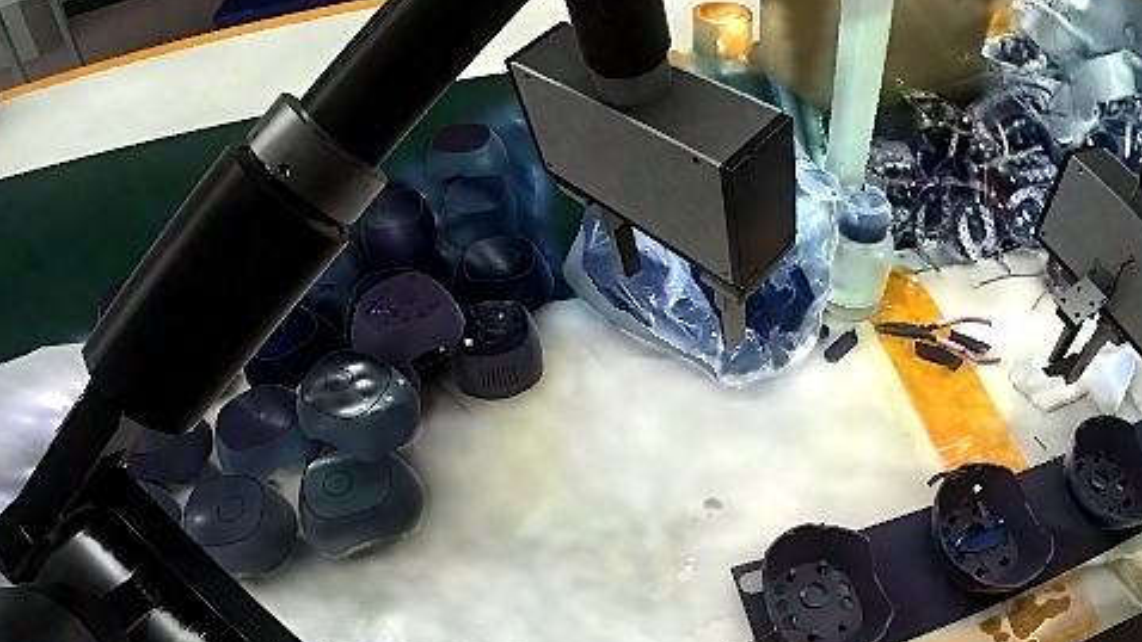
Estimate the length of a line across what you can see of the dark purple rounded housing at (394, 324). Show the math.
Real size ≈ 9.6 cm
Endpoints: (353, 343), (451, 298)
Size in pixels = √((451 - 353)² + (343 - 298)²) = 108 px
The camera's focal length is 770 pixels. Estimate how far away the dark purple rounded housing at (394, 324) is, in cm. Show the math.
Depth = focal length · real size / size in pixels = 770 · 9.6 / 108 = 68.4 cm
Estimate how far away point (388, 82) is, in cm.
23.1
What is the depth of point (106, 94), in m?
1.349
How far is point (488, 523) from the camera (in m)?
0.586
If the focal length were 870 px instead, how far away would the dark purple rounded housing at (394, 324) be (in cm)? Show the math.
Depth = focal length · real size / size in pixels = 870 · 9.6 / 108 = 77.3 cm
